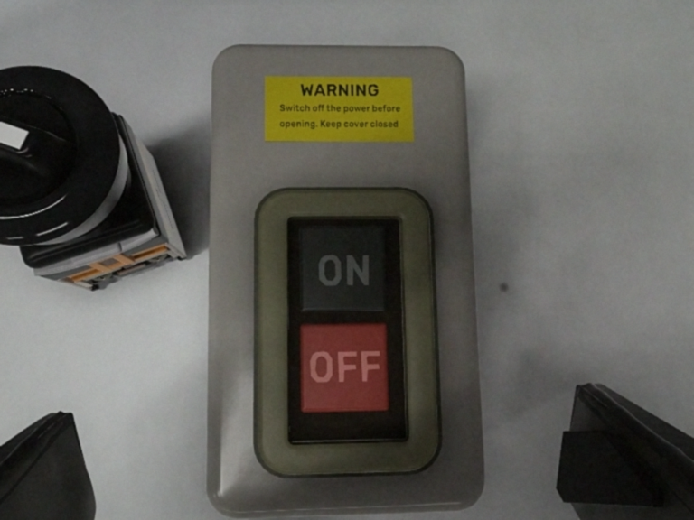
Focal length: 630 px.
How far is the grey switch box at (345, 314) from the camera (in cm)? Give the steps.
Physical size ≈ 9.2 cm
Opposite edges: (345, 45), (345, 515)
Size in pixels = 515 - 45 = 470 px
Depth = focal length · physical size / size in pixels = 630 · 9.2 / 470 = 12.3 cm
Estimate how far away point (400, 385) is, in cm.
11.9
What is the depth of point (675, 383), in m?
0.176
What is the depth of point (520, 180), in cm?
18.3
